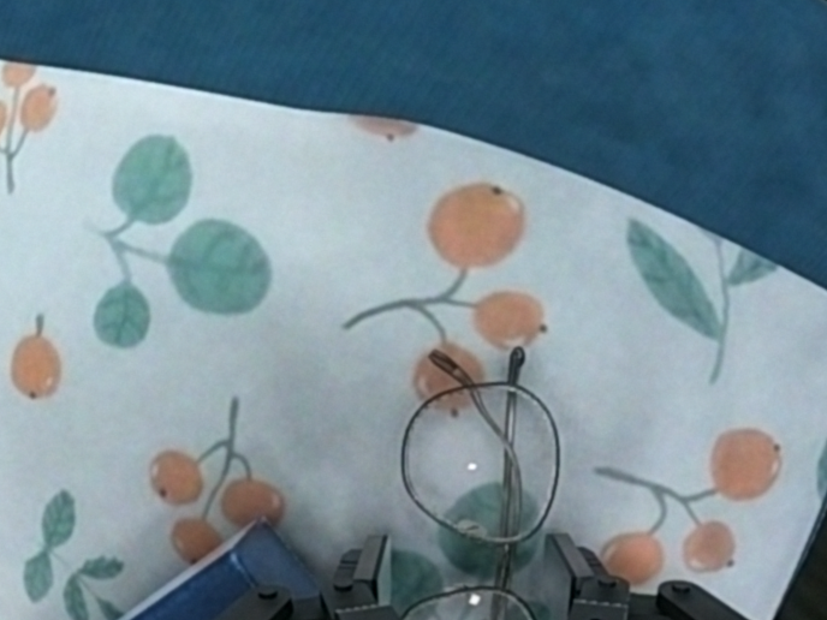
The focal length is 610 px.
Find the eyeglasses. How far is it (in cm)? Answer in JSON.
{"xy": [525, 451], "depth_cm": 17.6}
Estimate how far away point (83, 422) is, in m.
0.192
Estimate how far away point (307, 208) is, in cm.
18.2
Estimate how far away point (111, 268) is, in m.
0.185
